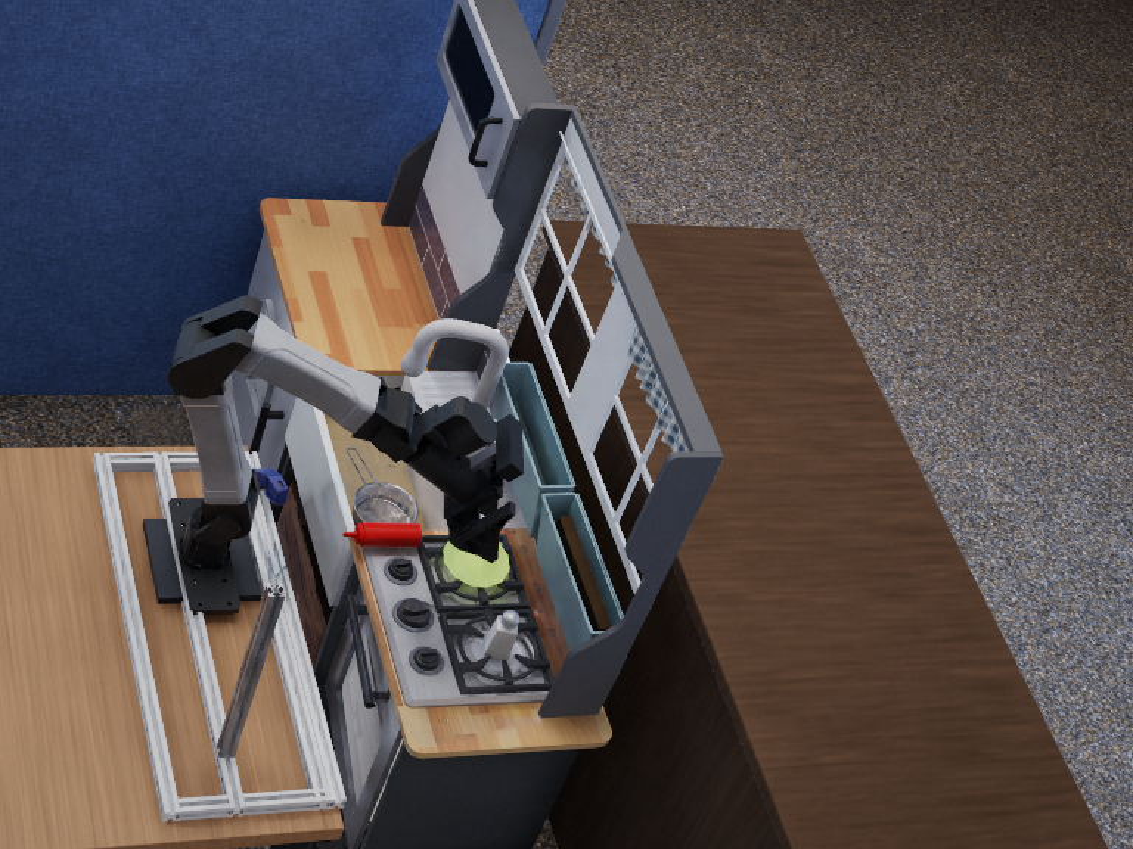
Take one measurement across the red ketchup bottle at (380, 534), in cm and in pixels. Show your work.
Physical size: about 11.0 cm
Edges: (343, 533), (421, 536)
Size in the image = sqrt((421 - 343)^2 + (536 - 533)^2) = 78 px
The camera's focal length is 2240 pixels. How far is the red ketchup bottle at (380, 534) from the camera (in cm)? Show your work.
Distance from the camera = focal length * physical size / size in the image = 2240 * 11.0 / 78 = 315.9 cm
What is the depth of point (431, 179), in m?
3.578
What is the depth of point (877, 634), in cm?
312.3
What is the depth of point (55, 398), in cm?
391.6
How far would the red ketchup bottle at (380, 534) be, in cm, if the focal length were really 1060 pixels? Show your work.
Distance from the camera = focal length * physical size / size in the image = 1060 * 11.0 / 78 = 149.5 cm
